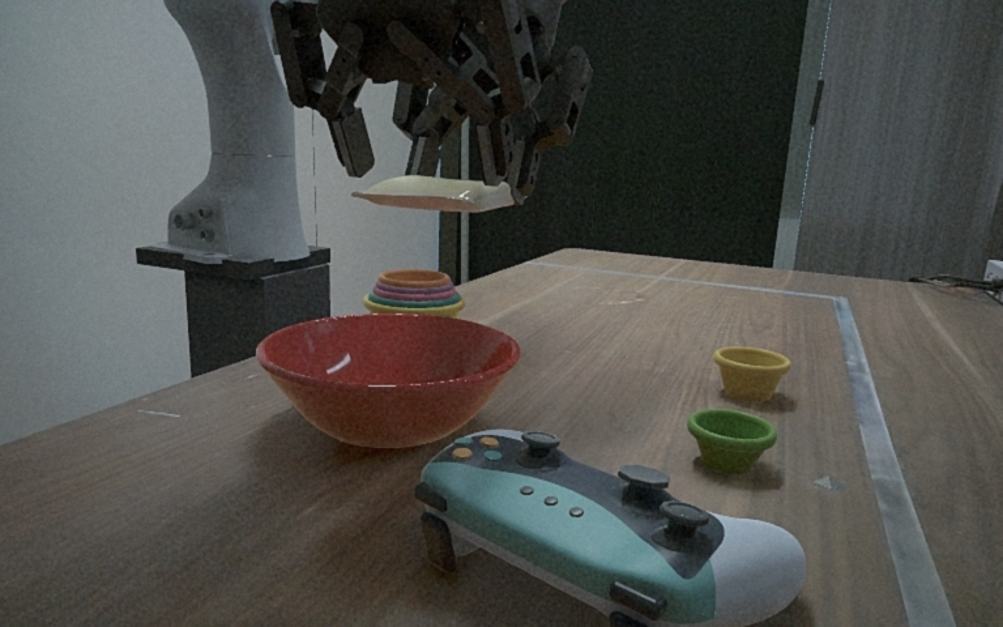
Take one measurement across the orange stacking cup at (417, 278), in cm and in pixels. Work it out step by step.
Real size ≈ 6.1 cm
Edge pixels: (377, 278), (450, 278)
Apparent size = 450 - 377 = 73 px
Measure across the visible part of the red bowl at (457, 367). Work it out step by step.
Real size ≈ 12.9 cm
Edge pixels: (273, 380), (502, 380)
Apparent size = 502 - 273 = 229 px
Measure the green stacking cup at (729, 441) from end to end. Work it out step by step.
Real size ≈ 4.3 cm
Edge pixels: (697, 441), (775, 441)
Apparent size = 775 - 697 = 78 px
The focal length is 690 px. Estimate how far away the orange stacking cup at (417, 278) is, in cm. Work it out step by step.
Distance = focal length × real size / apparent size = 690 × 6.1 / 73 = 57.7 cm
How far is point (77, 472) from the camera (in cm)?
37.3
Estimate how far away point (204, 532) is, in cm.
32.2
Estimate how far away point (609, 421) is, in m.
0.476
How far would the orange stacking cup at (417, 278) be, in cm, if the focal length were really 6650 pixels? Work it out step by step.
Distance = focal length × real size / apparent size = 6650 × 6.1 / 73 = 555.7 cm
